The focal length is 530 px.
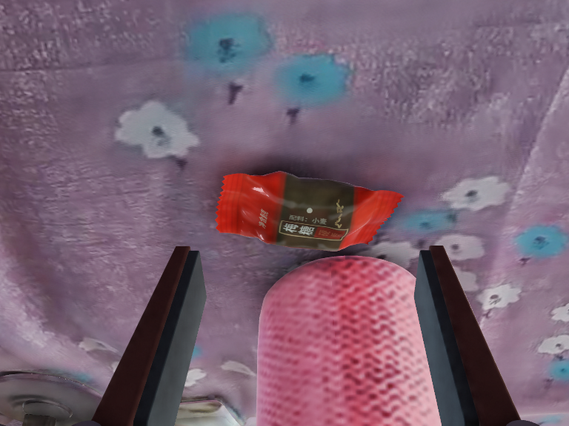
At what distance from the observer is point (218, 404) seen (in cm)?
34.9

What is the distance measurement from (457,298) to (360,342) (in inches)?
2.52

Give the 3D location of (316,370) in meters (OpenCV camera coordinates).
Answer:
(0.012, 0.057, 0.191)

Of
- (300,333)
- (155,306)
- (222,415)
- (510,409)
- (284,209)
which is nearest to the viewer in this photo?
(510,409)

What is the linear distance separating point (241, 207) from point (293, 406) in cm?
7.3

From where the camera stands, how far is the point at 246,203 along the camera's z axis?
0.190m

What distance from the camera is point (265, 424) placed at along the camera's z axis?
0.199 meters

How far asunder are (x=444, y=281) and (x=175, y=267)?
2.96 inches

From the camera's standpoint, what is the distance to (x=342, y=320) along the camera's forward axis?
0.654ft

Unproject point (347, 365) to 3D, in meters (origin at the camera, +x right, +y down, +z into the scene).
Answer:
(0.022, 0.055, 0.188)

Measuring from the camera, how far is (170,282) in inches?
5.82

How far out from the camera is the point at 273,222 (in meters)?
0.190

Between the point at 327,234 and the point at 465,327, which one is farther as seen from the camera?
the point at 327,234

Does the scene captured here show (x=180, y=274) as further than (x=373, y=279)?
No

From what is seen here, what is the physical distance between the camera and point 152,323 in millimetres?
135

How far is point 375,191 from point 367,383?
67 mm

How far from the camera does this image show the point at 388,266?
0.217 meters
